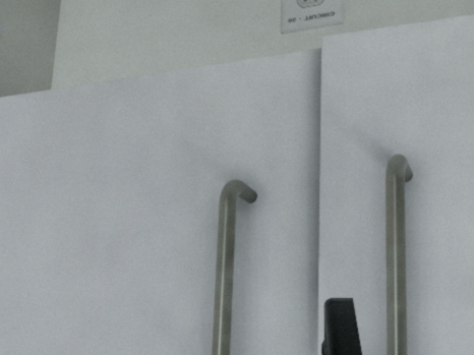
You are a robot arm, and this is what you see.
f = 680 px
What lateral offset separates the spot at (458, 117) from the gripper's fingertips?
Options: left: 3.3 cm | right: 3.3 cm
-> right: 3.3 cm
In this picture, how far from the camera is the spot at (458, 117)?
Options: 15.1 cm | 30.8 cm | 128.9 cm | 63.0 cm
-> 30.8 cm
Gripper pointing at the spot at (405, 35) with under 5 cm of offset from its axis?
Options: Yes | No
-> No
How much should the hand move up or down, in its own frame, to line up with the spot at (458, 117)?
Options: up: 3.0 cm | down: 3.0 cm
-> up: 3.0 cm
